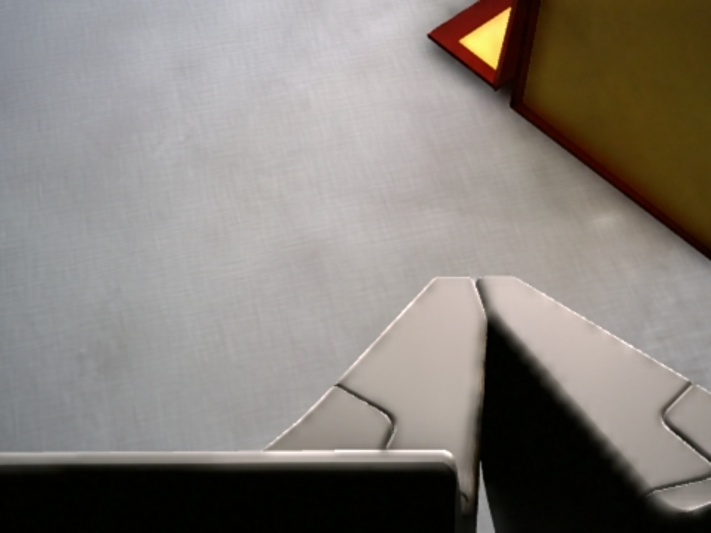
The spot at pixel (289, 245) and the spot at pixel (105, 532): distance?
A) 0.331 metres
B) 0.656 metres
C) 1.303 metres
A
Tell me the distance from the camera to the spot at pixel (491, 475).
A) 0.098 metres
B) 0.392 metres
C) 0.196 metres
A
Quick sanity check: the spot at pixel (696, 88) more than 0.2 metres out from the camera?
A) Yes
B) No
A
closer one? the spot at pixel (105, 532) / the spot at pixel (289, 245)
A) the spot at pixel (289, 245)
B) the spot at pixel (105, 532)
B
How far is the spot at pixel (511, 444) away from the spot at pixel (696, 88)?
A) 0.120 metres
B) 0.262 metres
C) 0.569 metres
B
When you look at this picture and think about how far things are from the camera, which would you say is nearer, the spot at pixel (511, 444) or the spot at pixel (102, 79)?
A) the spot at pixel (511, 444)
B) the spot at pixel (102, 79)
A
